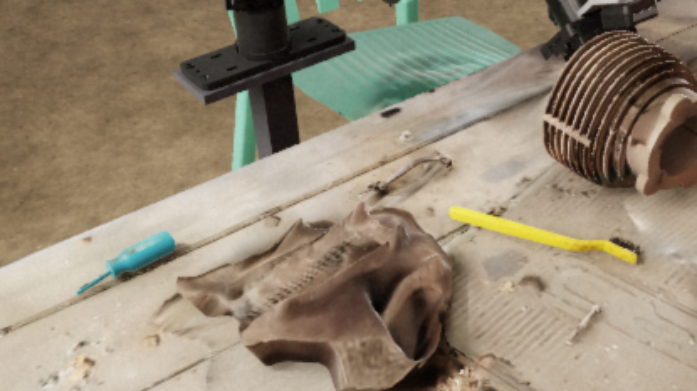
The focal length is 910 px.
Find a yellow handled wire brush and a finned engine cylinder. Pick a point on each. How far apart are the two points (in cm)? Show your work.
Yellow handled wire brush: at (630, 255), depth ≈ 76.9 cm
Finned engine cylinder: at (608, 106), depth ≈ 79.9 cm
Offset across the image ≈ 13.1 cm
Depth offset = 79.9 - 76.9 = 3.0 cm
Total distance = √(offset across the image² + depth offset²) = √(13.1² + 3.0²) = 13.4 cm
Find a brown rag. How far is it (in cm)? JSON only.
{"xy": [303, 301], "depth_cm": 71.5}
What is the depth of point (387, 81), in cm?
139.3
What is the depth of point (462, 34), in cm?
153.1
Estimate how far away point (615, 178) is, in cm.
83.0
